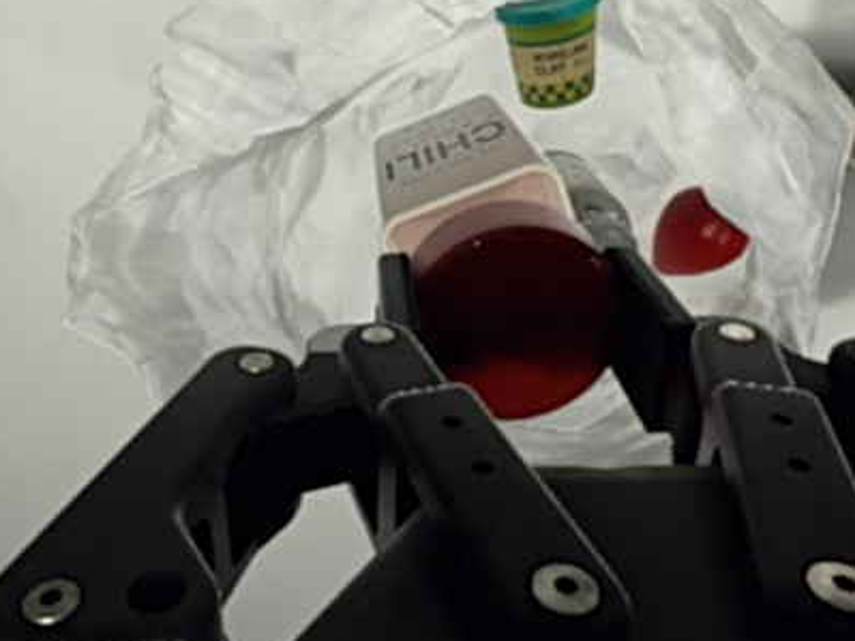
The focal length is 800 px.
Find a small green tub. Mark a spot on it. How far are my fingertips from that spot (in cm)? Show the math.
Where the fingertips would meet: at (501, 287), depth: about 17.1 cm
Small green tub: at (562, 71), depth: about 34.2 cm
Forward = object depth - fingertip depth = 34.2 - 17.1 = 17.1 cm
Right of the fingertips: about 5.8 cm
Down from the fingertips: about -9.4 cm
Straight-line distance = sqrt(forward^2 + right^2 + down^2) = sqrt(17.1^2 + 5.8^2 + (-9.4)^2) = 20.4 cm
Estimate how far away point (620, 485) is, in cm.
9.5
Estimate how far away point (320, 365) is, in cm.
12.8
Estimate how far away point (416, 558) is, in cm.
8.5
